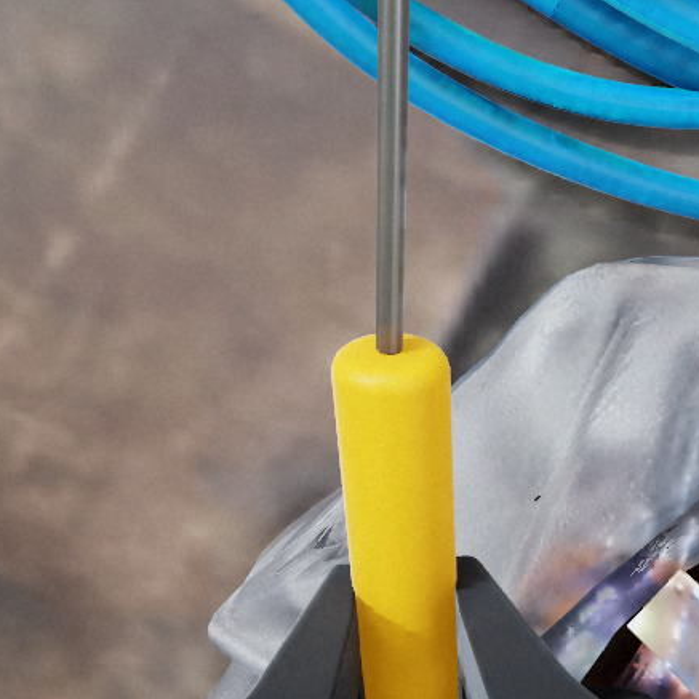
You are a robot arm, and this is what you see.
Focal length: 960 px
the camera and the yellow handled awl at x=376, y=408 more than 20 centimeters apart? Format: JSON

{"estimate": false}

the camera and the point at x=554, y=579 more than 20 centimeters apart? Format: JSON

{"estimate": true}

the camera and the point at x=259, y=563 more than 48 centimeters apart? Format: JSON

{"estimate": false}

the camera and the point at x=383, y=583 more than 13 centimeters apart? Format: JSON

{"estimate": false}

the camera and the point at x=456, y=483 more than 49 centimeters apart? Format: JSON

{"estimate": false}

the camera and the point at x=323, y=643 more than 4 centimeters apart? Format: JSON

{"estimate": true}

